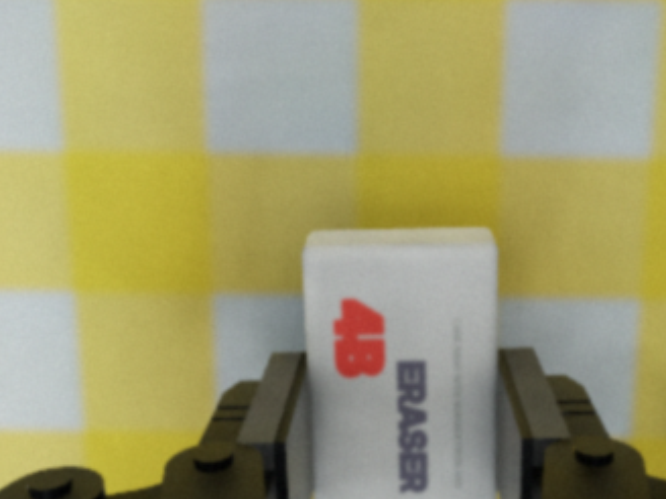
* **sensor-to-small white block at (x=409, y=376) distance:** 15 centimeters.
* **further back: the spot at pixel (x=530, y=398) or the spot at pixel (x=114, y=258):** The spot at pixel (x=114, y=258).
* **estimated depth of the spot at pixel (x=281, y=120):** 17 centimeters.
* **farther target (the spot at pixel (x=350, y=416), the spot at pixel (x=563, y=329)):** The spot at pixel (x=563, y=329).
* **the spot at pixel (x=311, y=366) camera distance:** 15 centimeters.
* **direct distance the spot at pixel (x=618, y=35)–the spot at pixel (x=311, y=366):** 8 centimeters.
